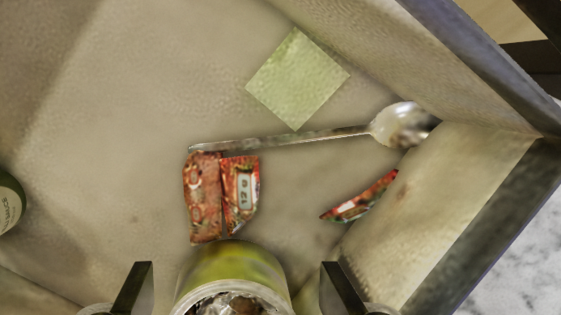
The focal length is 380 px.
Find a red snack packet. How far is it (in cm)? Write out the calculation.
Location: (201, 223)
Edge pixels: (201, 243), (202, 150)
Apparent size = sqrt((202 - 201)^2 + (243 - 150)^2) = 93 px
Physical size ≈ 7.0 cm
Distance from the camera = focal length * physical size / apparent size = 380 * 7.0 / 93 = 28.6 cm
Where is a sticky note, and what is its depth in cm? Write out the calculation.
Location: (289, 72)
Edge pixels: (271, 110), (322, 50)
Apparent size = sqrt((322 - 271)^2 + (110 - 50)^2) = 79 px
Physical size ≈ 5.1 cm
Distance from the camera = focal length * physical size / apparent size = 380 * 5.1 / 79 = 24.5 cm
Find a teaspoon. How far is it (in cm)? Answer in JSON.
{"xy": [396, 119], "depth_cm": 25.8}
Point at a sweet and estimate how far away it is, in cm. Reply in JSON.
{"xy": [343, 210], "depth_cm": 26.8}
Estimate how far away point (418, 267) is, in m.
0.20
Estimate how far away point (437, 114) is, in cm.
24.2
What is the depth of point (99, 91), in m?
0.26
